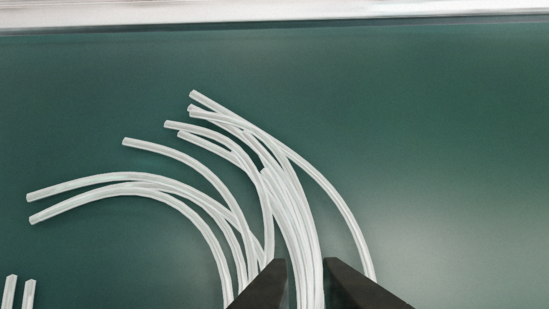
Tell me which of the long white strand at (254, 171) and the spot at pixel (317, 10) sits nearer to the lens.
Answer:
the long white strand at (254, 171)
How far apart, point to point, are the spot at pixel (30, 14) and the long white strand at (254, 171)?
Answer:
19.5 centimeters
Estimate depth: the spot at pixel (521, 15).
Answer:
22.8 centimeters
